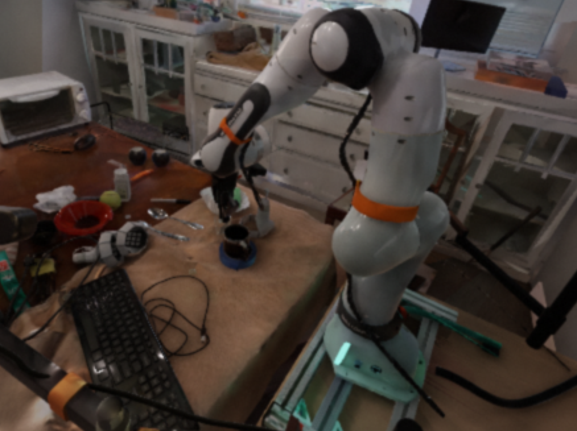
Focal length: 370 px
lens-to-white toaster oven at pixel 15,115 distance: 1.34m
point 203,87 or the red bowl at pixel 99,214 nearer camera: The red bowl at pixel 99,214
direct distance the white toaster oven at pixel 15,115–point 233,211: 1.03m
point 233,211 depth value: 1.02m
